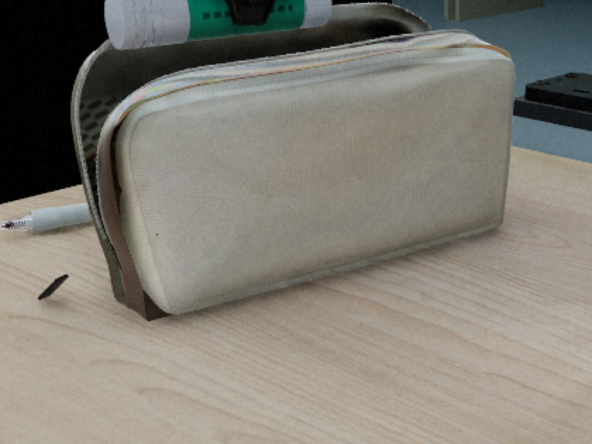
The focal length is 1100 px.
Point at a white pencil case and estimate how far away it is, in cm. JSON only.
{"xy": [279, 124], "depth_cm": 46.3}
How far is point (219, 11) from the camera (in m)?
0.464
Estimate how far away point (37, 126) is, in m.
1.698
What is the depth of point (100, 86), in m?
0.488
